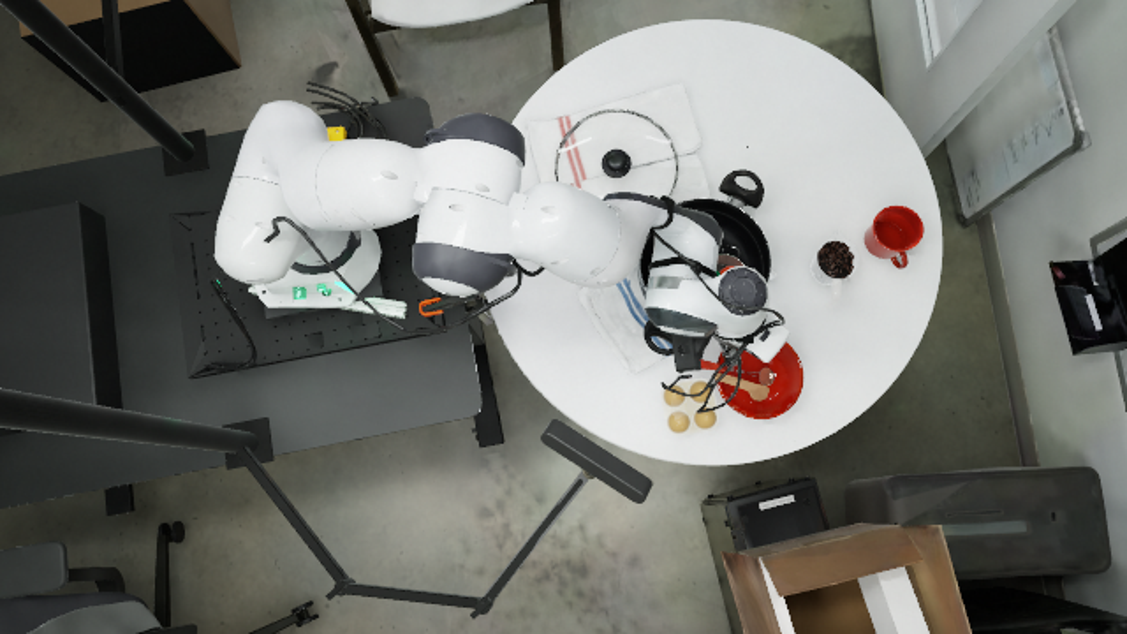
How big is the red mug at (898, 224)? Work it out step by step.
Real size ~ 11.0 cm
Edge pixels: (880, 258), (909, 207)
Size in pixels = sqrt((909 - 880)**2 + (258 - 207)**2) = 59 px
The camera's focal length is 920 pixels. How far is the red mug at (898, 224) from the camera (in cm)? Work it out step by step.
Depth = focal length * real size / size in pixels = 920 * 11.0 / 59 = 171.5 cm
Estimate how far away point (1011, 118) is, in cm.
219.3
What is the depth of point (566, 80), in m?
1.873
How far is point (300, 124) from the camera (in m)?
1.212
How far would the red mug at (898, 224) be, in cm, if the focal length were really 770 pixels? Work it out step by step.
Depth = focal length * real size / size in pixels = 770 * 11.0 / 59 = 143.6 cm
